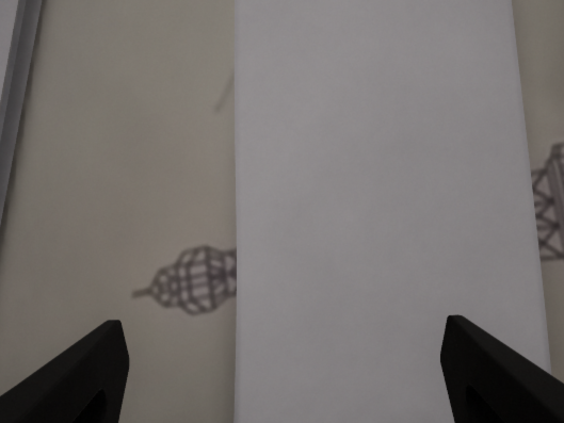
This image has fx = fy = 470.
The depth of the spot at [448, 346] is 11 cm.
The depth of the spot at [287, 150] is 17 cm.
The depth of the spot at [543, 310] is 17 cm.
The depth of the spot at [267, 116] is 17 cm.
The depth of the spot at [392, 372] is 17 cm.
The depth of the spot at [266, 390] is 16 cm.
